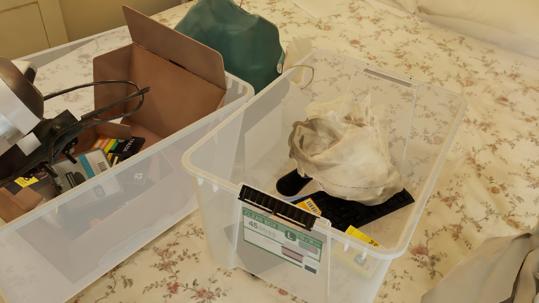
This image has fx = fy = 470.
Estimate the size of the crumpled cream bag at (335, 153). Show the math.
Actual size ~ 22.1 cm
Endpoints: (296, 162), (388, 143)
Apparent size = sqrt((388 - 296)**2 + (162 - 143)**2) = 94 px
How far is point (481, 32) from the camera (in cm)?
176.3
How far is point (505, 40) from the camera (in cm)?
173.2
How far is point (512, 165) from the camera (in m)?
1.218
